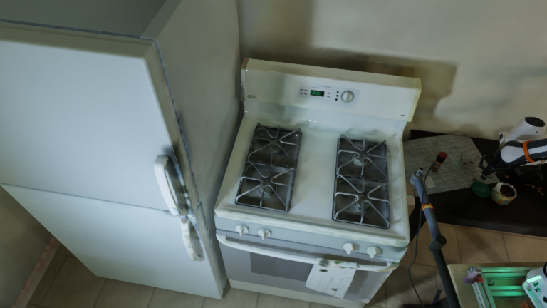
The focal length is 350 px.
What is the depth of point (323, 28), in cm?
156.4
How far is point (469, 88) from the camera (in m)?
1.68
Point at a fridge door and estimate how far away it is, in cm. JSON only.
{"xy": [161, 235], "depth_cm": 142.9}
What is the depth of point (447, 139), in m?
1.87
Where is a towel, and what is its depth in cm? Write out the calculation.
Location: (335, 281)
Edge pixels: (311, 268), (351, 281)
Apparent size = √((351 − 311)² + (281 − 268)²) = 42 px
Physical size ≈ 17.4 cm
Depth = focal length × physical size / apparent size = 350 × 17.4 / 42 = 145.0 cm
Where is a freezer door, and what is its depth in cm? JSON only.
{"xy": [51, 122], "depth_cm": 95.3}
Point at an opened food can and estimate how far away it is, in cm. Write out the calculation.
Location: (496, 195)
Edge pixels: (495, 201), (511, 185)
Apparent size = √((511 − 495)² + (201 − 185)²) = 23 px
Physical size ≈ 10.4 cm
Depth = focal length × physical size / apparent size = 350 × 10.4 / 23 = 158.3 cm
